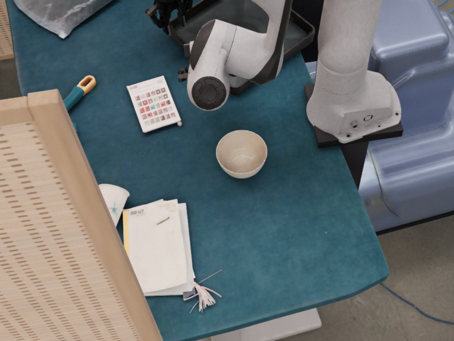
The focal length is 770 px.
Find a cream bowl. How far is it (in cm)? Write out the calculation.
Location: (245, 148)
Opposite edges: (224, 135), (259, 170)
Size in the image = √((259 - 224)² + (170 - 135)²) = 49 px
Real size ≈ 11.9 cm
Distance from the camera = focal length · real size / size in the image = 770 · 11.9 / 49 = 187.0 cm
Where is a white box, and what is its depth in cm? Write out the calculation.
Location: (150, 104)
Opposite edges: (136, 112), (172, 99)
Size in the image = √((172 - 136)² + (112 - 99)²) = 38 px
Real size ≈ 9.5 cm
Distance from the camera = focal length · real size / size in the image = 770 · 9.5 / 38 = 192.5 cm
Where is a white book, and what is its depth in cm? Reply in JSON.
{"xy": [148, 249], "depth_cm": 168.9}
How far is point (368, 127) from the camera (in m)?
1.81
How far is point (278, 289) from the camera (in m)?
1.64
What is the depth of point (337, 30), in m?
1.47
